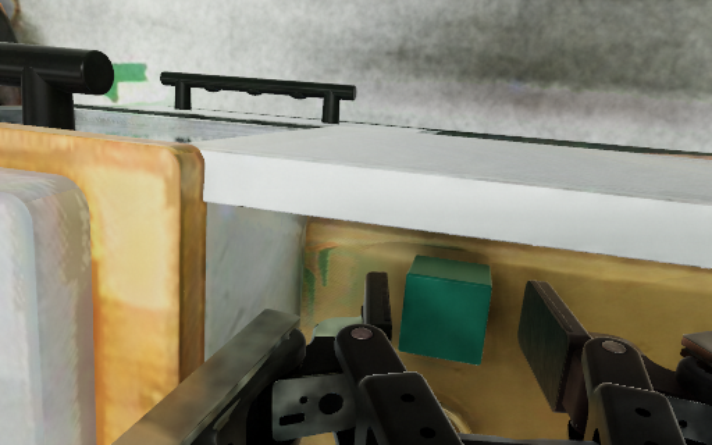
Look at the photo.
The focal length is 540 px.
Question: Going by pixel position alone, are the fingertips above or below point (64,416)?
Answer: above

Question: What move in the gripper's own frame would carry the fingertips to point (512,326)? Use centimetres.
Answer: 2.6 centimeters right, 1.9 centimeters down and 2.1 centimeters forward

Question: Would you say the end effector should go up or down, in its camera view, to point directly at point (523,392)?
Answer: down

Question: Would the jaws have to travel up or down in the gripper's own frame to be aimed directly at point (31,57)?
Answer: up

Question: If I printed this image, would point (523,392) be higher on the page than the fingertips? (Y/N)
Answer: N

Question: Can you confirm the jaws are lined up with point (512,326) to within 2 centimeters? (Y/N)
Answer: N

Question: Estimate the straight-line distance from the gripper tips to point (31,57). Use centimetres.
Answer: 16.3 centimeters

